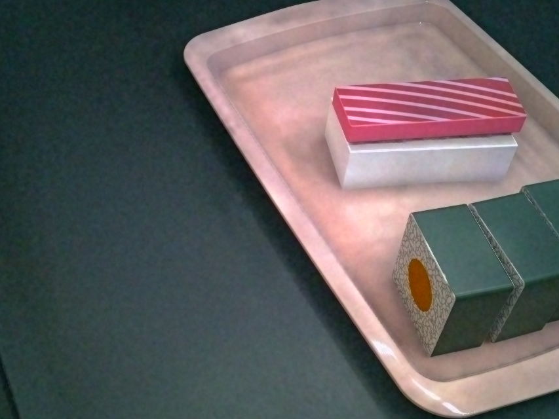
> Point <1, 344> and the striped block seen at <470, 102>: which is further from the camera?
The striped block seen at <470, 102> is more distant.
> Camera-to-point <134, 348> range in millimetres?
268 millimetres.
> What is the Euclidean distance between point <24, 377> and point <134, 348> in millimetres?
About 37 millimetres, straight-line.
> Which is farther away in this picture, point <104, 193> or point <24, 377>?
Point <104, 193>, I'd say.
> Give me the depth of point <204, 385>. Answer in millimetres.
Point <204, 385> sits about 261 millimetres away.
> Quick one: point <122, 122> nearer the lens than point <25, 279>? Yes or no?
No.
